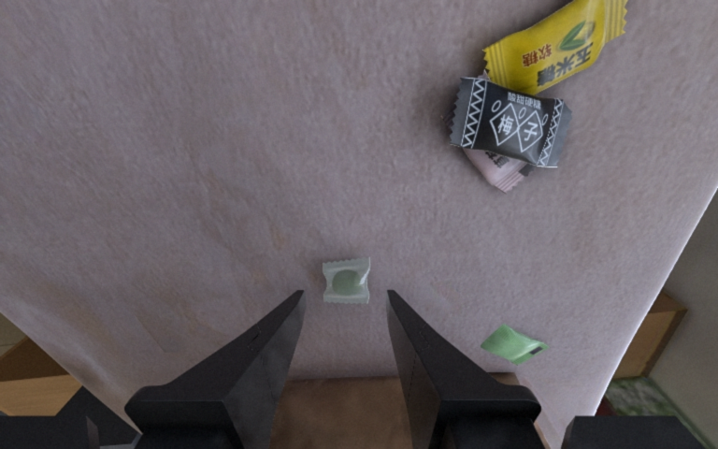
Q: What distance separates the light green candy near (518, 343) from the camera? Tell me briefly.
A: Approximately 17.7 centimetres.
Q: Looking at this photo, what's the depth of the black candy near (479, 108)? Tell me briefly.
A: 10.2 centimetres.
Q: If you measured from the camera, would the spot at pixel (598, 207) or the spot at pixel (599, 81) be closer? Tell me briefly.
A: Going with the spot at pixel (599, 81).
Q: How far does the camera sit from the yellow candy near (557, 41)? Tell me briefly.
A: About 9.4 centimetres from the camera.
Q: how far is it the light green candy near (518, 343) to the black candy near (479, 108)
Tell me briefly.
A: They're about 15.7 centimetres apart.
Q: Find which of the spot at pixel (606, 136) and the spot at pixel (107, 238) lies farther from the camera. Tell me briefly.
A: Farther: the spot at pixel (107, 238)
Q: Looking at this photo, what's the depth of the spot at pixel (511, 371)? Tell me briefly.
A: Around 19.9 centimetres.
